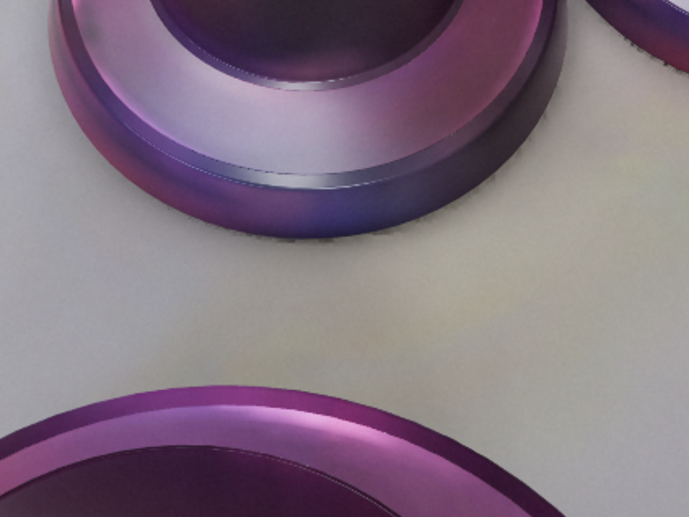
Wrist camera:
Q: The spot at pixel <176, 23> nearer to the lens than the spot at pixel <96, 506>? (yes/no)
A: no
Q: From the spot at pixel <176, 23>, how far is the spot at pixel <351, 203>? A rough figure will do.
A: 4 cm
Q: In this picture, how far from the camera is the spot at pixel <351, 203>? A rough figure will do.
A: 22 cm
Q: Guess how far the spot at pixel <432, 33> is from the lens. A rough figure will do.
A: 22 cm
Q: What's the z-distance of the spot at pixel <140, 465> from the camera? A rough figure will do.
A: 8 cm
